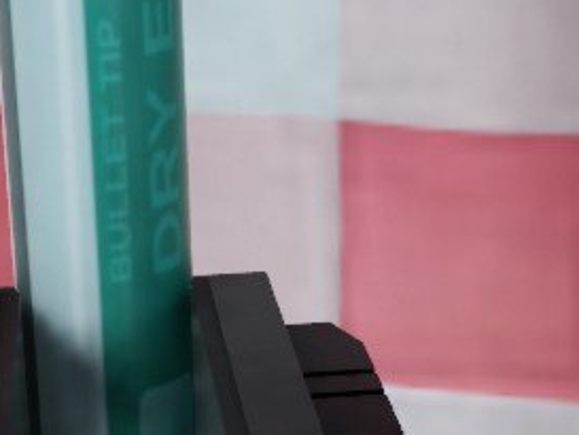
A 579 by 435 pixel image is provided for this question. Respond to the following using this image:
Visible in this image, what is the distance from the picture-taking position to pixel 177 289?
15.0 centimetres

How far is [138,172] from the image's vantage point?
0.144m

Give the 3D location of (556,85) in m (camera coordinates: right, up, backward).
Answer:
(0.037, 0.018, -0.261)

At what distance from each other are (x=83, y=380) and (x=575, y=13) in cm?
12.8

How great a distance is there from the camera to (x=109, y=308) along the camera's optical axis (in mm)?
147

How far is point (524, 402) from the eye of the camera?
0.277m

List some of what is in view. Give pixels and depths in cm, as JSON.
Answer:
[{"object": "teal marker", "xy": [126, 249], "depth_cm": 14.6}]

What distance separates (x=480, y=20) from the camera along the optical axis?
0.260 meters

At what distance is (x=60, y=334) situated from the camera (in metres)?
0.148

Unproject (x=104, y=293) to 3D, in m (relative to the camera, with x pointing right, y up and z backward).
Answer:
(-0.015, -0.006, -0.146)

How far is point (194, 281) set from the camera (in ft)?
0.502

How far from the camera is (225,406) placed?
12.9 centimetres
